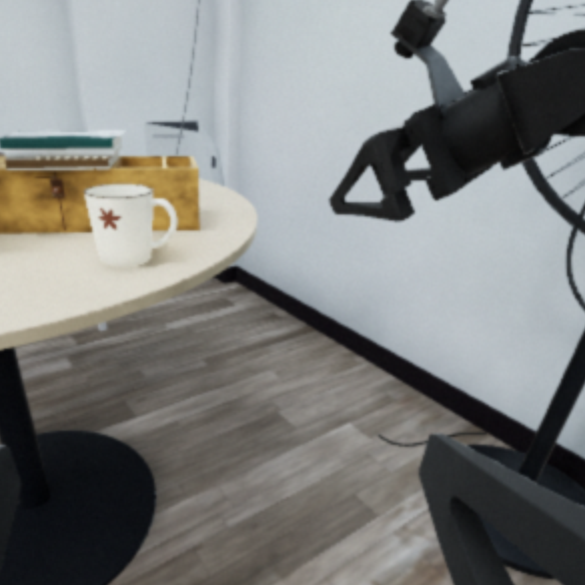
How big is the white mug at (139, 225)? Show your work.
Real span ~ 9.6 cm
Endpoints: (92, 225), (176, 225)
Apparent span = 176 - 92 = 84 px
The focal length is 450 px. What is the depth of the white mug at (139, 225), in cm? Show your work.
Depth = focal length * real span / apparent span = 450 * 9.6 / 84 = 51.4 cm
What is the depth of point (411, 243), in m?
1.501
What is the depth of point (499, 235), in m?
1.258
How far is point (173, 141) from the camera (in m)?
1.802
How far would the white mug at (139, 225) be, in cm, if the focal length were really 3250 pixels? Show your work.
Depth = focal length * real span / apparent span = 3250 * 9.6 / 84 = 371.4 cm
